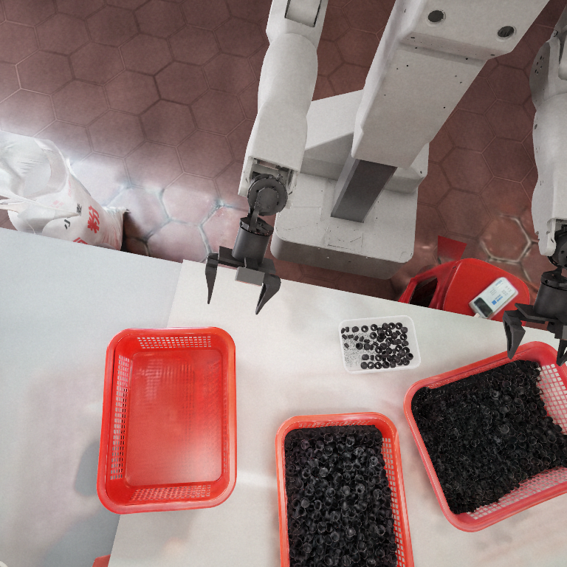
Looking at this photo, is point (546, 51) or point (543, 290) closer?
point (543, 290)

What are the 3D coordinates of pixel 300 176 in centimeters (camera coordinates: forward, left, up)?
(162.2, -6.0, 38.7)

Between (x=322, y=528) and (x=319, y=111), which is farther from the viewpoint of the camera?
(x=319, y=111)

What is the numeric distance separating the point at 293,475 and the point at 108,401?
392 millimetres

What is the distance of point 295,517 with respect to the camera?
2.854ft

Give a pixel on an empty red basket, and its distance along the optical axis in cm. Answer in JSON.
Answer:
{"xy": [175, 397], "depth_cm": 97.2}

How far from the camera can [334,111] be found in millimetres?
1507

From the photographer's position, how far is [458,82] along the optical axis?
36.25 inches

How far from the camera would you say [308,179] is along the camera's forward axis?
5.324 ft

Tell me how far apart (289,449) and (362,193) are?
2.719ft

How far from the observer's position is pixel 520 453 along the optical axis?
0.990 m

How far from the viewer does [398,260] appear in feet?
5.117

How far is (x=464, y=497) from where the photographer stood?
36.52 inches

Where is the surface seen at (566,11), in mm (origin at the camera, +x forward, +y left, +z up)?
(852, -540, 519)

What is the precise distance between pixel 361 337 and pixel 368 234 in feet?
2.020

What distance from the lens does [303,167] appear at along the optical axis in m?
1.592

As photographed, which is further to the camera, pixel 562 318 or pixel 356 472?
pixel 356 472

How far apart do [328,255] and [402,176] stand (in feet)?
1.227
